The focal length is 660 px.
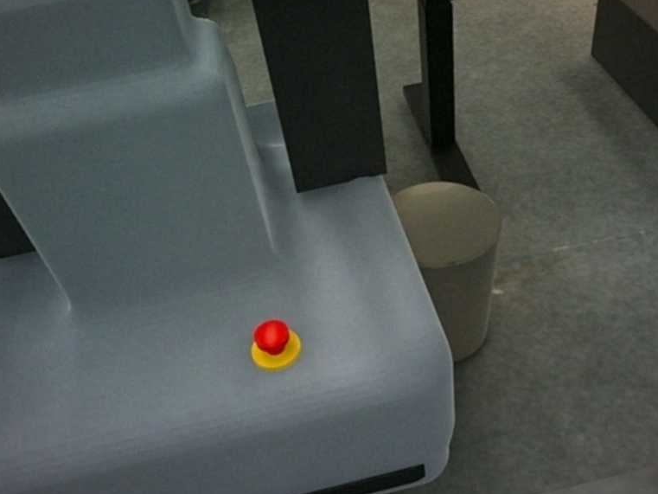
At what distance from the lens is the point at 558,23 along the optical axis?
2070 mm

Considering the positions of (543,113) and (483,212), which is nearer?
(483,212)

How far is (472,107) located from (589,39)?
49.8 cm

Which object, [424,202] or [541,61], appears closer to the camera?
[424,202]

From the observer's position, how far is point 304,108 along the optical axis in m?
0.903

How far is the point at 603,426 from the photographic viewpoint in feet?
3.476

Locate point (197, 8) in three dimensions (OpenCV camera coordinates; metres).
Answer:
(-0.500, -0.912, 2.562)

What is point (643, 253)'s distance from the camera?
1319 mm

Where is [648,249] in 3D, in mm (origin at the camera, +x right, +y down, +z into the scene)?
(651, 5, 1324)

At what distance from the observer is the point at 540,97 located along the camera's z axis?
1783 millimetres

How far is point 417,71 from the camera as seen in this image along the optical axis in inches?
77.92

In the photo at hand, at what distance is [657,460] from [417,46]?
58.09 inches

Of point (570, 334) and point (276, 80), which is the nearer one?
point (276, 80)

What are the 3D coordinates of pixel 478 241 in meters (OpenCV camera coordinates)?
(0.234, -0.008, 1.023)

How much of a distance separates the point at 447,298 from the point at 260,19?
0.513 meters

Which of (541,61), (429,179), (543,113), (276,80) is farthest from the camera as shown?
(541,61)

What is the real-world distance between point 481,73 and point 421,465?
1349mm

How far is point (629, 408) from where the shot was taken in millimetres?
1074

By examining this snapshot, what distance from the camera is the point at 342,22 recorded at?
2.731 ft

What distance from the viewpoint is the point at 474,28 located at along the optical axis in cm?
212.9

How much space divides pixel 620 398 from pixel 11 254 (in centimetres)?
98.9

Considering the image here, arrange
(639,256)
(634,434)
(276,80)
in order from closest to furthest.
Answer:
(276,80), (634,434), (639,256)

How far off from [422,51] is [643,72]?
586 mm
